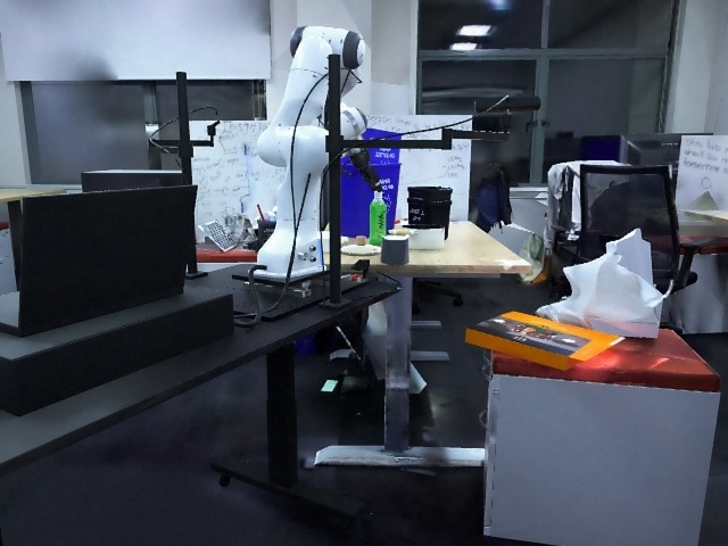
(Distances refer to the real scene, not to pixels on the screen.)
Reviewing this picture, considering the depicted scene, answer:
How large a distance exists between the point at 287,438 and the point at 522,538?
73.8 cm

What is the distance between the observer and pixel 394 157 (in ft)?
7.913

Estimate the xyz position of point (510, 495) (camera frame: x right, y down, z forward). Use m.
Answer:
(0.413, 0.628, 1.612)

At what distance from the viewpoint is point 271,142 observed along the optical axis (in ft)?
5.040

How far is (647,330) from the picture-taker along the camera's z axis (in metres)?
1.618

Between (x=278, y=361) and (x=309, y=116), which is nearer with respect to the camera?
(x=309, y=116)

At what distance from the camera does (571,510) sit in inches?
62.35

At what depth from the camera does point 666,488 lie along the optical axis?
1517mm

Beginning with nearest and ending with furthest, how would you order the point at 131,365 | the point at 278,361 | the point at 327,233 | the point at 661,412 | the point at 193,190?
the point at 131,365, the point at 193,190, the point at 661,412, the point at 278,361, the point at 327,233

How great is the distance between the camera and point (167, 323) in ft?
3.481

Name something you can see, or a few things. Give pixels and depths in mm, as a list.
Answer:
- gray cup [399,254]: 1836 mm
- green bottle [377,203]: 2166 mm
- orange food box [510,334]: 1594 mm
- white pot [432,233]: 2079 mm
- white plastic bag [623,292]: 1604 mm
- laptop [109,272]: 1013 mm

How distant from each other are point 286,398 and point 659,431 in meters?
1.024

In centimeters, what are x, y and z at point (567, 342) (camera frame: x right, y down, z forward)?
(54.7, 18.8, 153.8)

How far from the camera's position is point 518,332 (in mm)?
1614

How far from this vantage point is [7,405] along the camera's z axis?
0.846 meters

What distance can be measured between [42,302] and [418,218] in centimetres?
159.6

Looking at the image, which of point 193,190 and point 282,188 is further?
point 282,188

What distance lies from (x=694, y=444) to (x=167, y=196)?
55.75 inches
